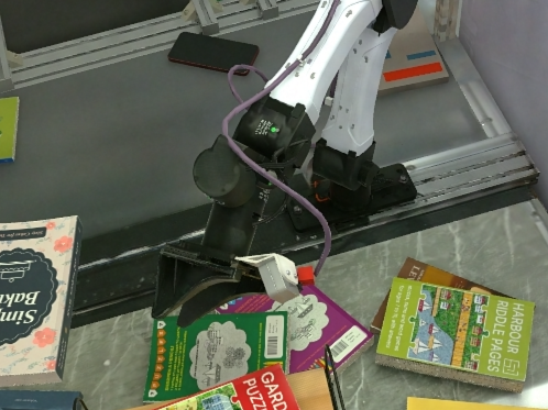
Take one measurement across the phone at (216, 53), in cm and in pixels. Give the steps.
True span ~ 15.7 cm
Endpoints: (172, 45), (254, 61)
Span in pixels = sqrt((254 - 172)**2 + (61 - 45)**2) = 84 px
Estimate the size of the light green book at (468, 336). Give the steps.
True span ~ 19.9 cm
Endpoints: (383, 320), (529, 348)
Span in pixels = sqrt((529 - 383)**2 + (348 - 320)**2) = 149 px
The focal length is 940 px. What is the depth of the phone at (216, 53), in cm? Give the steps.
Depth = focal length * true span / span in pixels = 940 * 15.7 / 84 = 175.7 cm
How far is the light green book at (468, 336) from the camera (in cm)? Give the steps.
Depth = focal length * true span / span in pixels = 940 * 19.9 / 149 = 125.5 cm
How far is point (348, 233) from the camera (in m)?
1.47
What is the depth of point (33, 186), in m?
1.56
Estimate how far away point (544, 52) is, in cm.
134.9
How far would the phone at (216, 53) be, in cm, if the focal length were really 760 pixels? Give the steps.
Depth = focal length * true span / span in pixels = 760 * 15.7 / 84 = 142.0 cm
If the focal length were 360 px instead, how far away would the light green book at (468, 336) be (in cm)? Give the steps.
Depth = focal length * true span / span in pixels = 360 * 19.9 / 149 = 48.1 cm
